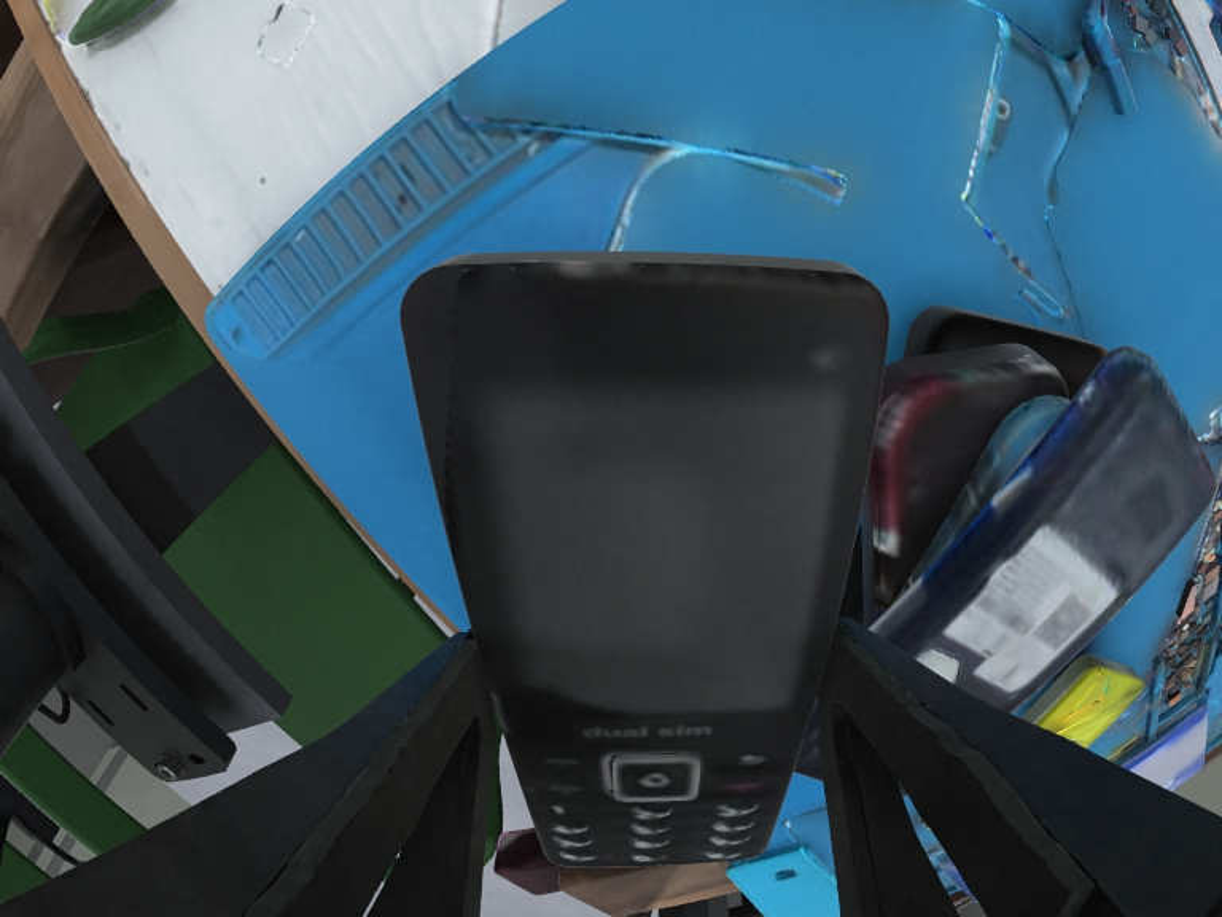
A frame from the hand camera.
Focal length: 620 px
Width-wise, the black keypad phone at pixel column 686, row 403 comes in at 2.1 inches.
The black keypad phone at pixel column 686, row 403 appears at a camera distance of 2.7 inches.
